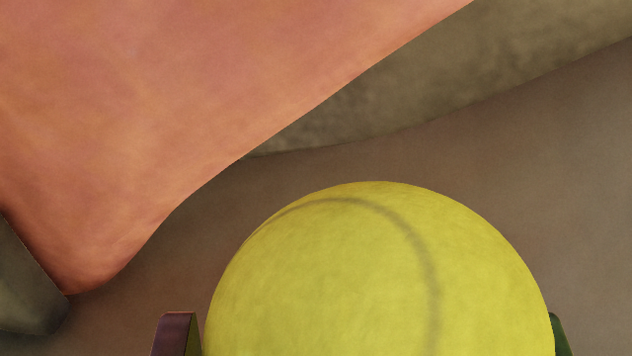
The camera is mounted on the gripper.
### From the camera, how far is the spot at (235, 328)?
~4.4 in.

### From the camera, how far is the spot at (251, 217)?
~13.7 in.

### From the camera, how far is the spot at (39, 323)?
~12.6 in.

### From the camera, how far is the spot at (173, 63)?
~7.6 in.

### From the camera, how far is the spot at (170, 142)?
~8.6 in.

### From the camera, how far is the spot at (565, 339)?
~4.9 in.

